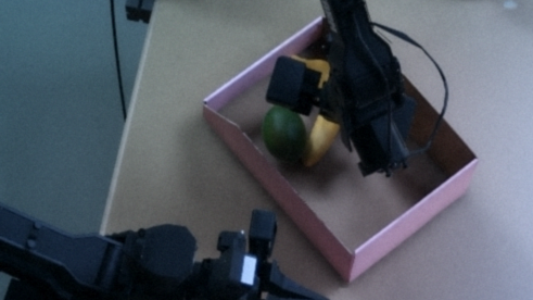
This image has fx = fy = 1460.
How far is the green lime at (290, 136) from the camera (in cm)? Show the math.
True span ≈ 6.3 cm
Edges: (261, 127), (307, 142)
Span in pixels = √((307 - 261)² + (142 - 127)²) = 48 px
Depth = focal length · true span / span in pixels = 1460 · 6.3 / 48 = 191.6 cm
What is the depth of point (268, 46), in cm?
201.1
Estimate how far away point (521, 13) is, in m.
2.05
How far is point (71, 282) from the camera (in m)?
1.60
